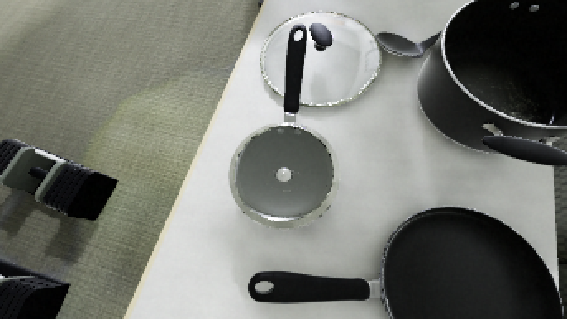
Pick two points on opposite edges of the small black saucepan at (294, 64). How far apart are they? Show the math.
Actual span ≈ 15.4 cm
Edges: (287, 122), (299, 23)
Apparent span = √((299 − 287)² + (122 − 23)²) = 100 px
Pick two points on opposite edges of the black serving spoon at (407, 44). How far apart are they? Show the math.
Actual span ≈ 9.7 cm
Edges: (380, 44), (431, 44)
Apparent span = 431 − 380 = 51 px
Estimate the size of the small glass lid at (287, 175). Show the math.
Actual span ≈ 15.2 cm
Edges: (228, 175), (340, 175)
Apparent span = 340 − 228 = 112 px
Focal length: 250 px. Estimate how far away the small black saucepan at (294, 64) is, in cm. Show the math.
Distance from the camera = focal length × actual span ÷ apparent span = 250 × 15.4 ÷ 100 = 38.5 cm
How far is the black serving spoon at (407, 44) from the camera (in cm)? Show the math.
Distance from the camera = focal length × actual span ÷ apparent span = 250 × 9.7 ÷ 51 = 47.5 cm
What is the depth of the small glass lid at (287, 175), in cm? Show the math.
Distance from the camera = focal length × actual span ÷ apparent span = 250 × 15.2 ÷ 112 = 33.9 cm
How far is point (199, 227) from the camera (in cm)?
40.1
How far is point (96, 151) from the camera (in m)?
1.00
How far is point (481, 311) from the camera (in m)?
0.32
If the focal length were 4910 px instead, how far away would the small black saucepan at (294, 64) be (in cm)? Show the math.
Distance from the camera = focal length × actual span ÷ apparent span = 4910 × 15.4 ÷ 100 = 756.1 cm
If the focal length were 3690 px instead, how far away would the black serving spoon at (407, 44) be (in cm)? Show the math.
Distance from the camera = focal length × actual span ÷ apparent span = 3690 × 9.7 ÷ 51 = 701.8 cm
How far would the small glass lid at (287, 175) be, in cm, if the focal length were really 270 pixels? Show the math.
Distance from the camera = focal length × actual span ÷ apparent span = 270 × 15.2 ÷ 112 = 36.6 cm
